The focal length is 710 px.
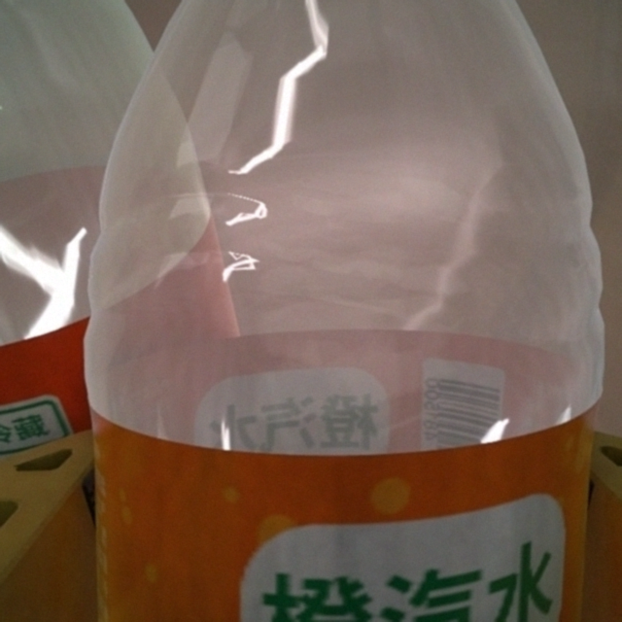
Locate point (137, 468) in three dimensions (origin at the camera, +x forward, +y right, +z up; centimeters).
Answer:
(6.4, -1.6, -1.4)

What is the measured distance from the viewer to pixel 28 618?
0.213 feet

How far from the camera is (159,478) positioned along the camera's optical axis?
2.44 inches

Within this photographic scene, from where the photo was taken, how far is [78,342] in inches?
3.60

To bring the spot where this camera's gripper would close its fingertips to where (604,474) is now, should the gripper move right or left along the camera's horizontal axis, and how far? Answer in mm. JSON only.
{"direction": "right", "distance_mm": 29}

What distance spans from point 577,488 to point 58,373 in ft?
0.210

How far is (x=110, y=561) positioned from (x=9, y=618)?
0.011m

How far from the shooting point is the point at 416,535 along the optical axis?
5.8 centimetres

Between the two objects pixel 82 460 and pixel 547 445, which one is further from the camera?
pixel 82 460

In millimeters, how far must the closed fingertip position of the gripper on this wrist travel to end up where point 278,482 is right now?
42

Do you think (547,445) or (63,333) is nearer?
(547,445)

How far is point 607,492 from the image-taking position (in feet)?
0.243

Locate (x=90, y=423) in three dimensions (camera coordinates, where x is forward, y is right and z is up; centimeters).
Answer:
(9.8, -3.1, -1.6)

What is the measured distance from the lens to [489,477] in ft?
0.192

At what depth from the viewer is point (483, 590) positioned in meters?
0.060

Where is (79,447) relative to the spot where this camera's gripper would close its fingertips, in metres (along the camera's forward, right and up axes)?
(-0.011, -0.032, 0.003)

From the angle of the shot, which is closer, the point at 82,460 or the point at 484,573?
the point at 484,573

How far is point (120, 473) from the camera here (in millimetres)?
66

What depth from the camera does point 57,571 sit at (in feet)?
0.236

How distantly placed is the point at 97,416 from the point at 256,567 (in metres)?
0.022

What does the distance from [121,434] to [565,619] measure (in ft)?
0.152

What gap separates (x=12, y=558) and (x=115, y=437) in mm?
14

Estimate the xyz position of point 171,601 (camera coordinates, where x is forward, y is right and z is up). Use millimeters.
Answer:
(63, -12, -26)
